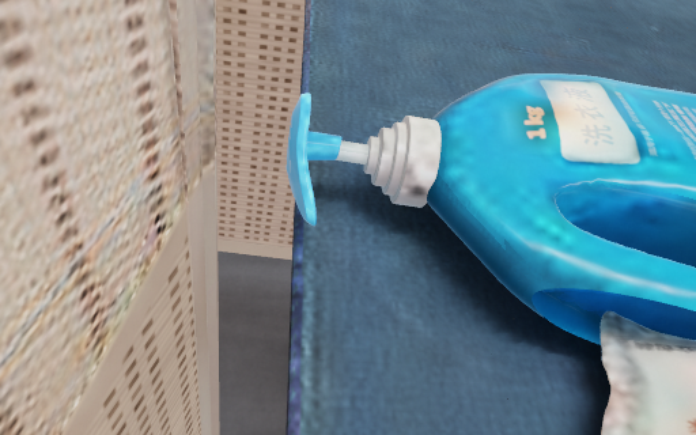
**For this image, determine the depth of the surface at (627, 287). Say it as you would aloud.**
Seven inches.

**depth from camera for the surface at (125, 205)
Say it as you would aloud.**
Ten inches.

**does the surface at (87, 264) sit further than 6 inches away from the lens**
Yes.

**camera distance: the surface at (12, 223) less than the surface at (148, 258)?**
Yes.

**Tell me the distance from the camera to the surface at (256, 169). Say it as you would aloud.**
Thirty-seven inches.

